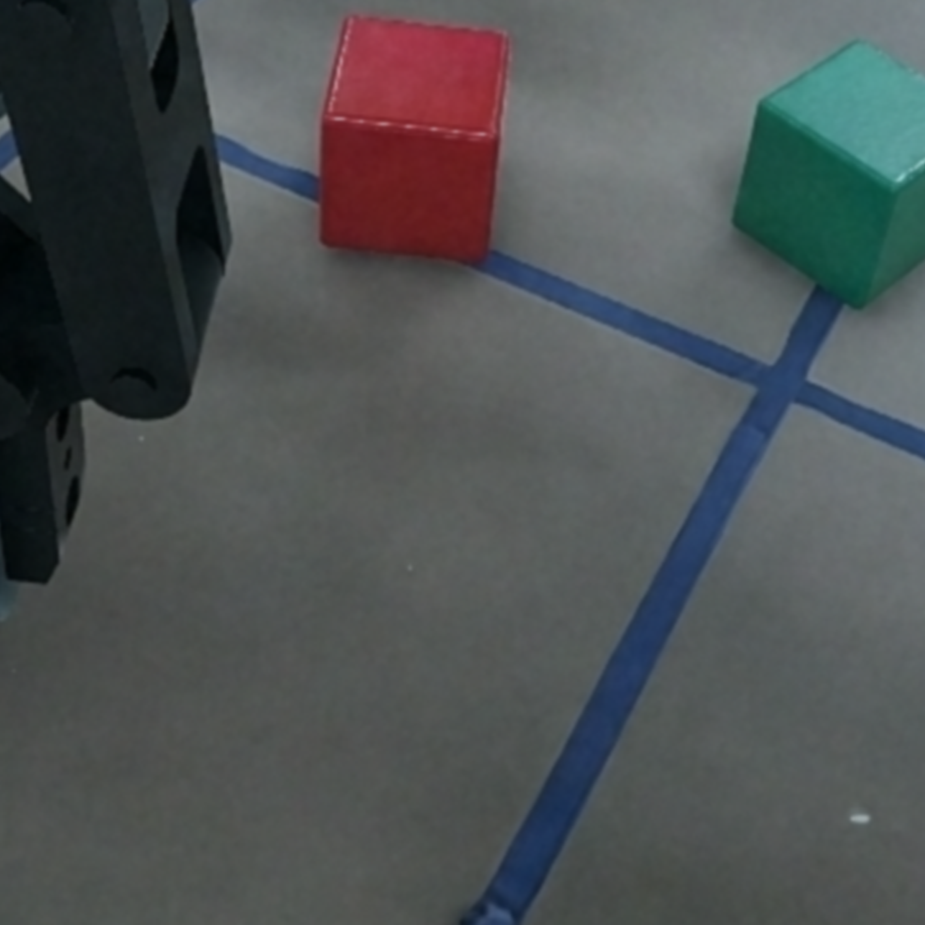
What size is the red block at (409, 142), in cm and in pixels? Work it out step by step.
Real span ≈ 6.7 cm
Endpoints: (397, 255), (422, 23)
Span in pixels = sqrt((422 - 397)^2 + (255 - 23)^2) = 233 px
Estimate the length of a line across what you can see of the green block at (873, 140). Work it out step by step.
Real span ≈ 6.7 cm
Endpoints: (796, 268), (915, 71)
Span in pixels = sqrt((915 - 796)^2 + (268 - 71)^2) = 230 px
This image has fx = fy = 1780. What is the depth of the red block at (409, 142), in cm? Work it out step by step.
Distance from the camera = focal length * real span / span in pixels = 1780 * 6.7 / 233 = 51.2 cm
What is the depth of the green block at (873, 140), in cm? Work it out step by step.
Distance from the camera = focal length * real span / span in pixels = 1780 * 6.7 / 230 = 51.9 cm
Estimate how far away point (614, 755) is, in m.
0.41
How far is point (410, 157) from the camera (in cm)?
48.7
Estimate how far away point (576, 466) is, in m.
0.47
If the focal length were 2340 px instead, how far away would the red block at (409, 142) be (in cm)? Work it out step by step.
Distance from the camera = focal length * real span / span in pixels = 2340 * 6.7 / 233 = 67.3 cm
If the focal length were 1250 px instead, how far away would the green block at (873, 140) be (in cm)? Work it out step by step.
Distance from the camera = focal length * real span / span in pixels = 1250 * 6.7 / 230 = 36.4 cm
